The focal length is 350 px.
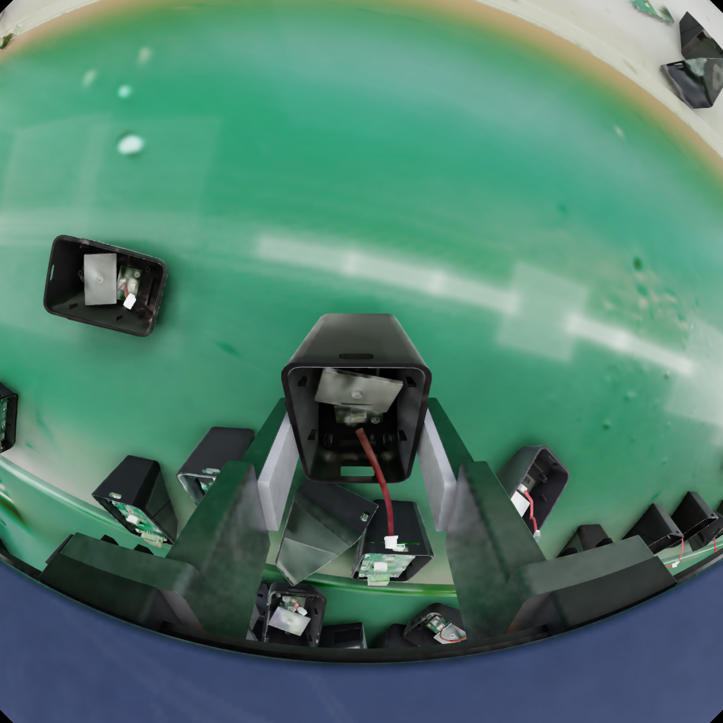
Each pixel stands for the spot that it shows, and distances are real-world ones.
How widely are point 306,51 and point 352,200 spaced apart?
0.091 m

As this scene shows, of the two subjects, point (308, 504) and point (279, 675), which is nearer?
point (279, 675)

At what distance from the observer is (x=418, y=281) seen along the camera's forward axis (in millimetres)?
165

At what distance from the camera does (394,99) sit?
0.452 feet

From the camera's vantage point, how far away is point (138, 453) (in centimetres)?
19.0

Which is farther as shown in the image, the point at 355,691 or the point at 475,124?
the point at 475,124

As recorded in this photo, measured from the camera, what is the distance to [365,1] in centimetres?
11.7

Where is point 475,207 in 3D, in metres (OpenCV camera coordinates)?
(0.057, -0.077, 0.154)

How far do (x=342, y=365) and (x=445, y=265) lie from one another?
99 millimetres

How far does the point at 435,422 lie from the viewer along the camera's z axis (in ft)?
0.348

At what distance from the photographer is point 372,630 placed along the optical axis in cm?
23.5

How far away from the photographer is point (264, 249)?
0.159m

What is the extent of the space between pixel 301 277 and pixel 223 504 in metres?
0.123

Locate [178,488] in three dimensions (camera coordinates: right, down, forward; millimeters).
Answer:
(-122, 84, 198)

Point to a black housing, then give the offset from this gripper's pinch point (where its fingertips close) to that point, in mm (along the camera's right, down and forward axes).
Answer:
(365, 366), offset (2, -21, -37)

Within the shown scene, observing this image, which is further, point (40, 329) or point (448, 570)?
point (448, 570)

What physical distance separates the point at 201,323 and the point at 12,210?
190 mm

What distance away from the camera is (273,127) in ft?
0.461
